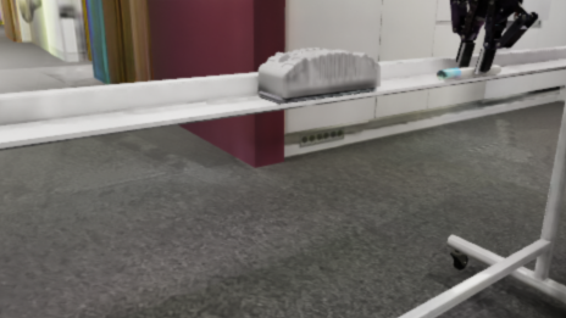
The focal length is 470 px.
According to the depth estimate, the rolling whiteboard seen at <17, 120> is 0.412 m from the camera.
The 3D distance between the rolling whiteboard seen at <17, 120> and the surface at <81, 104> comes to 0.052 m.
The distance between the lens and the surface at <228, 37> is 2.254 m.
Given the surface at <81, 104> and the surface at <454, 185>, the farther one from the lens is the surface at <454, 185>.
